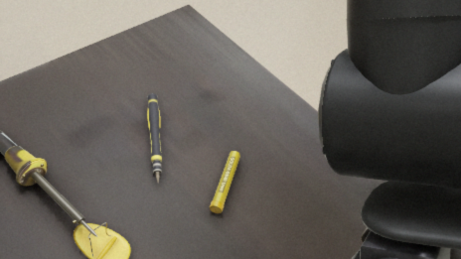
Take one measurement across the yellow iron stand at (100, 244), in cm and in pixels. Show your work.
Physical size ≈ 3.9 cm
Opposite edges: (88, 258), (113, 231)
Apparent size = √((113 - 88)² + (258 - 231)²) = 37 px
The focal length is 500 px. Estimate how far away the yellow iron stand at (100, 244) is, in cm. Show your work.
Depth = focal length · physical size / apparent size = 500 · 3.9 / 37 = 52.7 cm
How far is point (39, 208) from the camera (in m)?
0.557
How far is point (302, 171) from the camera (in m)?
0.674
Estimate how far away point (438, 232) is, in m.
0.266
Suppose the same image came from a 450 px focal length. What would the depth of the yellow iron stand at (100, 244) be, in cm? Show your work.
Depth = focal length · physical size / apparent size = 450 · 3.9 / 37 = 47.4 cm
